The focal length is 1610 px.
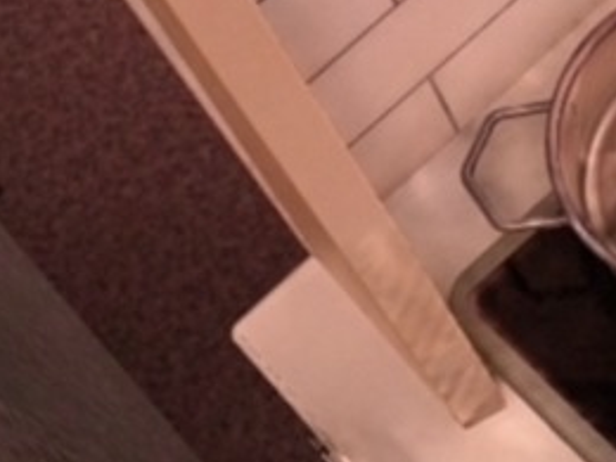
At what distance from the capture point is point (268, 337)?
46.8 centimetres

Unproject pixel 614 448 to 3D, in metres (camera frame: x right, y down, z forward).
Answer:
(0.081, 0.058, 0.420)

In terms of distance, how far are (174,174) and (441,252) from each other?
82.5cm

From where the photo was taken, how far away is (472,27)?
1.459 ft

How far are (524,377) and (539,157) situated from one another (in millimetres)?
70

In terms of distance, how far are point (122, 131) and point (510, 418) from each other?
35.52 inches

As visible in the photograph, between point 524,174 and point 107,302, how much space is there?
810mm

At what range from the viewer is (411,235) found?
46.8 centimetres

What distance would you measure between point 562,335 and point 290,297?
3.26 inches

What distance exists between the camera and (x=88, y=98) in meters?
1.329

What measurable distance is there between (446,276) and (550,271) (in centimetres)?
3.1

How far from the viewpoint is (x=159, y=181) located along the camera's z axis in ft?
4.183

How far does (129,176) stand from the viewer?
1.285 meters

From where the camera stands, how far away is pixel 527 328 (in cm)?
44.1

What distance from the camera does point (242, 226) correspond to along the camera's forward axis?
1.236 metres

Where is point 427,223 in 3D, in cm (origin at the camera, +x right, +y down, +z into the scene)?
(3.5, -0.2, 46.8)

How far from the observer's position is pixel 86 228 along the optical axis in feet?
4.188

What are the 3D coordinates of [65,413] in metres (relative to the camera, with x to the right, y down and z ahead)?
(-0.111, 0.083, 0.746)
